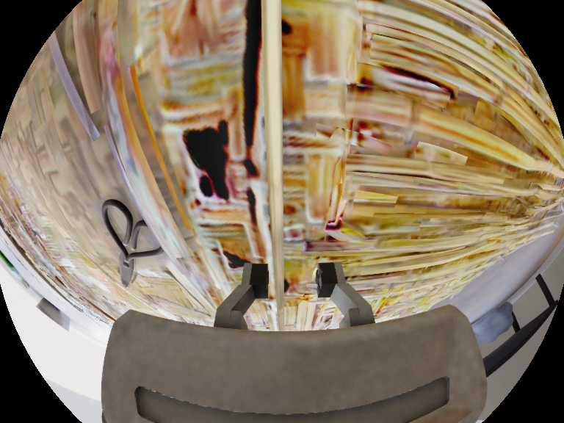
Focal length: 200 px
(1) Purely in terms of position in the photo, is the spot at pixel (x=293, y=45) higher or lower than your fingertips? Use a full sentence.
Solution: The spot at pixel (x=293, y=45) is higher in the photo.
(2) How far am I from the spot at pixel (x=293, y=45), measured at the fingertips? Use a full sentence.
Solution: From the end effector fingertips to the spot at pixel (x=293, y=45) it is 12.7 centimetres.
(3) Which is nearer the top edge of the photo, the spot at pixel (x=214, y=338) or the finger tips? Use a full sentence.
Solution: The finger tips are closer to the top edge than the spot at pixel (x=214, y=338).
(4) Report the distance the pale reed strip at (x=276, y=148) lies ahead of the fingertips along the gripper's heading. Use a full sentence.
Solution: Projected onto the approach axis, the distance from the fingertips to the pale reed strip at (x=276, y=148) comes to 1.3 centimetres.
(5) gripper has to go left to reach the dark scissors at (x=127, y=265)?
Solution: yes
